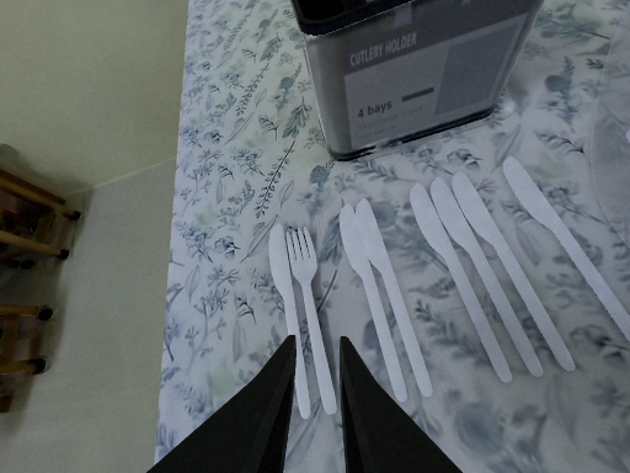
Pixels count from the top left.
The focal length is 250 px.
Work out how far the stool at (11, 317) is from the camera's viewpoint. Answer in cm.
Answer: Close to 112.0 cm.
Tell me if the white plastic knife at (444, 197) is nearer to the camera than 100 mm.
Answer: No.
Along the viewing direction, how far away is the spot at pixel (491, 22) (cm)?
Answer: Estimated at 17.5 cm.
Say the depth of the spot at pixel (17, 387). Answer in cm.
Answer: The depth is 113.9 cm.
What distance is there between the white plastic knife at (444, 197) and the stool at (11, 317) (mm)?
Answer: ~1794 mm
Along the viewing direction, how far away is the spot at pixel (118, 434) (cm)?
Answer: Approximately 95.7 cm.
